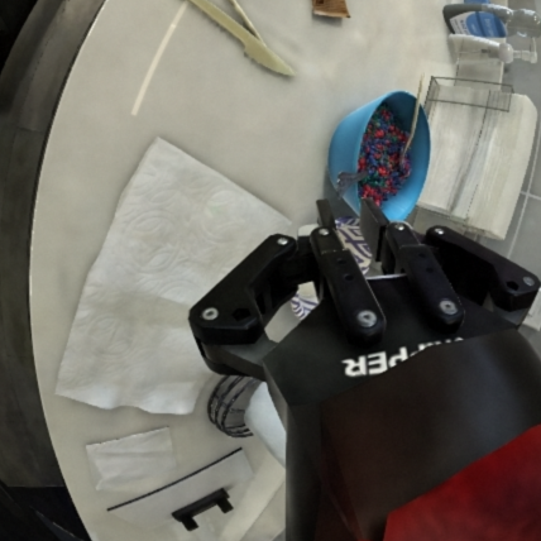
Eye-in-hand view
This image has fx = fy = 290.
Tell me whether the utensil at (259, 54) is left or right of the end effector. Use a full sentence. With the gripper as reference, the utensil at (259, 54) sits to the left.
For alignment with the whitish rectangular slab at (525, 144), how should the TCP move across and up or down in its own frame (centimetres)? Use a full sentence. It's 33.9 cm to the right and 3.4 cm up in the gripper's frame.
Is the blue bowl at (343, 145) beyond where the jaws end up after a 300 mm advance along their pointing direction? No.
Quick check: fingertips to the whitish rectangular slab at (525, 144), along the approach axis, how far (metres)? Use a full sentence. To be level with the whitish rectangular slab at (525, 144), the gripper must still advance 0.195 m.
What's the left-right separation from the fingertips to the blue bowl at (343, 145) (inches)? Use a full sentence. The left/right displacement of the blue bowl at (343, 145) relative to the tool tip is 1.2 in to the right.
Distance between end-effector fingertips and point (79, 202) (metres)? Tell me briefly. Point (79, 202) sits 0.198 m from the gripper's fingertips.
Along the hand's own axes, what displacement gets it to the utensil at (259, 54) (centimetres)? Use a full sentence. Shift 5.5 cm to the left, 10.5 cm up and 13.3 cm forward.
